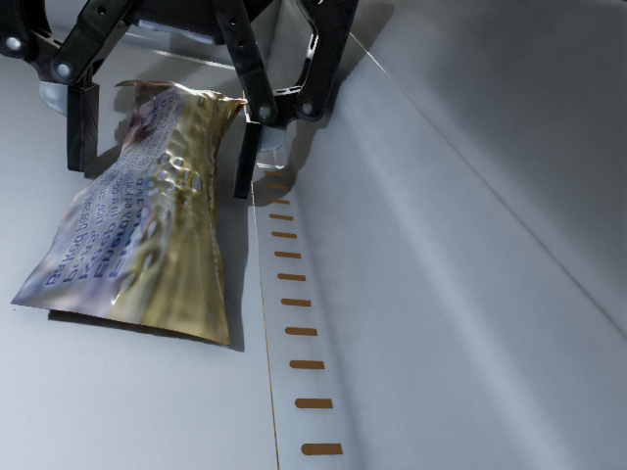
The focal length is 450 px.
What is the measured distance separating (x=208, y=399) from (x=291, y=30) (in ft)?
0.938

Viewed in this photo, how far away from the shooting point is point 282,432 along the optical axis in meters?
0.137

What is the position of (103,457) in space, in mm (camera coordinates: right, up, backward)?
(-55, -58, -118)

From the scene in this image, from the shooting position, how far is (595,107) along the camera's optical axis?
10.3cm

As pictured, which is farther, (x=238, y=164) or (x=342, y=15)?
(x=238, y=164)

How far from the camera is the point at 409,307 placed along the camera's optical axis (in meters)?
0.119

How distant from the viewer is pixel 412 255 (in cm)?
12.2

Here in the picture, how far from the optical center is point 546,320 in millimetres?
84

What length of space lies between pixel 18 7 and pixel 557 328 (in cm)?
20.8

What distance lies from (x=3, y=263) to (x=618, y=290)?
184mm

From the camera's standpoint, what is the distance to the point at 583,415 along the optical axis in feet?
0.234

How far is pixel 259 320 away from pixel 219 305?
1.9 cm

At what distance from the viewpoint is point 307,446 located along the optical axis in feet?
0.442

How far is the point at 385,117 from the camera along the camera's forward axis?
0.164 metres

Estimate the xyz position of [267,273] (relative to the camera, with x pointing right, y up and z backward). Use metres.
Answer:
(-0.020, -0.017, -0.195)

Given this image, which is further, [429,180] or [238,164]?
[238,164]

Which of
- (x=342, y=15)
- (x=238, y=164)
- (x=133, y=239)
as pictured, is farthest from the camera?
(x=238, y=164)

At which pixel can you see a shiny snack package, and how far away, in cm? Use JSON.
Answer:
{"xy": [133, 213], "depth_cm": 16.8}
